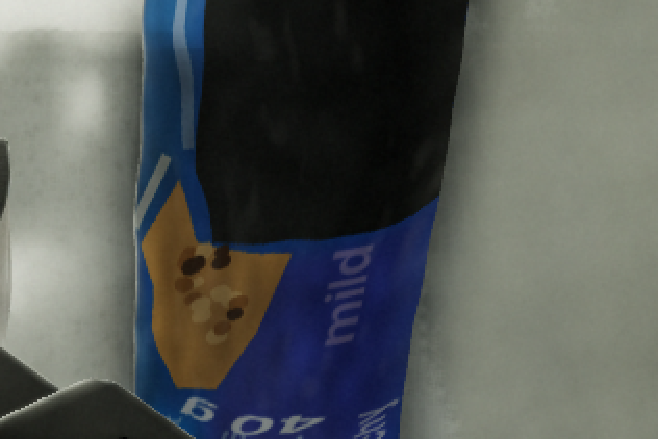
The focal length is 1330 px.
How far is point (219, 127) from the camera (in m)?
0.193
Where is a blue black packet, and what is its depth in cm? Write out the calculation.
Pixel: (238, 323)
Endpoints: (141, 108), (453, 102)
Apparent size = sqrt((453 - 141)^2 + (108 - 102)^2) = 312 px
Actual size: about 4.7 cm
Distance from the camera = focal length * actual size / apparent size = 1330 * 4.7 / 312 = 20.0 cm
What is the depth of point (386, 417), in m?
0.216
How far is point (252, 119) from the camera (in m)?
0.193
